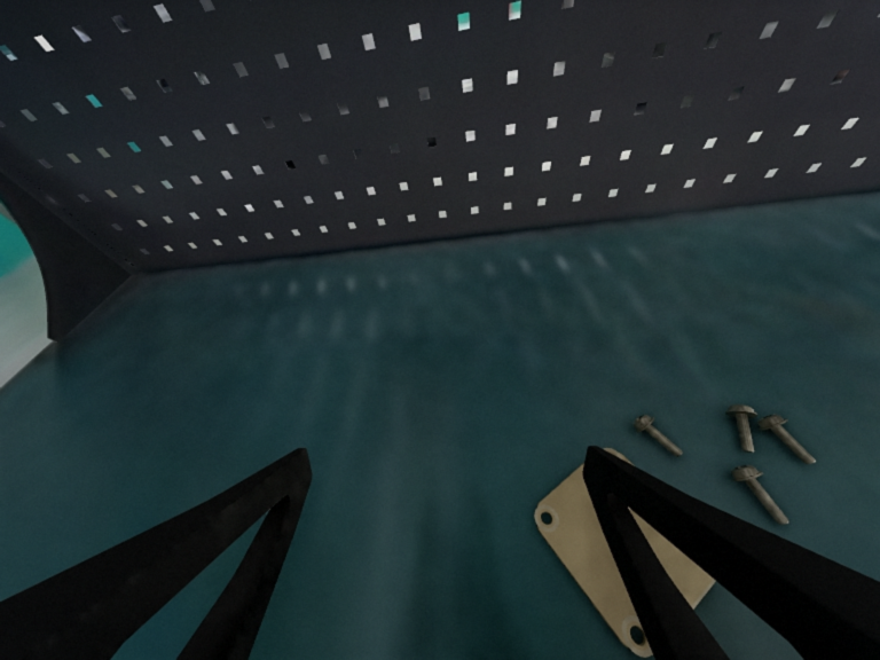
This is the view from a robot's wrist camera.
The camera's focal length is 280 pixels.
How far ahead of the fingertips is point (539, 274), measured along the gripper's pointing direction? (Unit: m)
Point (539, 274): 0.215 metres.
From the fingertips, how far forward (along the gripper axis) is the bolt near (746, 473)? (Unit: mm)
39 millimetres forward.
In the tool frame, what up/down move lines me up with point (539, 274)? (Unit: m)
Go 0.034 metres up.
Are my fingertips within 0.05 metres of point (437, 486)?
No
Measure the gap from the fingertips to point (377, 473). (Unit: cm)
The gap is 11.3 centimetres.
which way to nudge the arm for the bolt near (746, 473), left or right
Right.
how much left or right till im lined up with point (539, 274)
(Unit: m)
Roughly 0.099 metres right for point (539, 274).
